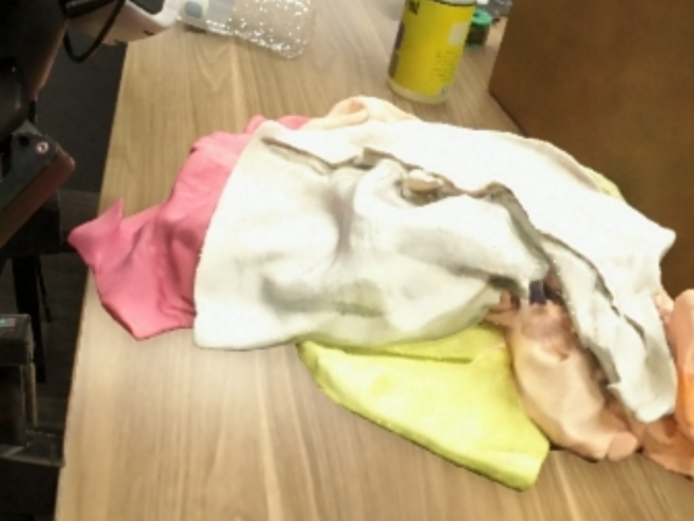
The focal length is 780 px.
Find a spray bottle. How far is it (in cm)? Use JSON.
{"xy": [428, 65], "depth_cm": 72.1}
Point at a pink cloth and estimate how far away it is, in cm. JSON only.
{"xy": [147, 251], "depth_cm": 48.1}
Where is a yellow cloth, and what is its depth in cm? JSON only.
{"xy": [447, 408], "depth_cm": 42.6}
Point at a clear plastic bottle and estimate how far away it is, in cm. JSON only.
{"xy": [281, 15], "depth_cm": 76.2}
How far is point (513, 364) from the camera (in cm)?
43.0
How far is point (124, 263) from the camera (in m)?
0.487
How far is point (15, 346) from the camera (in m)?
0.318
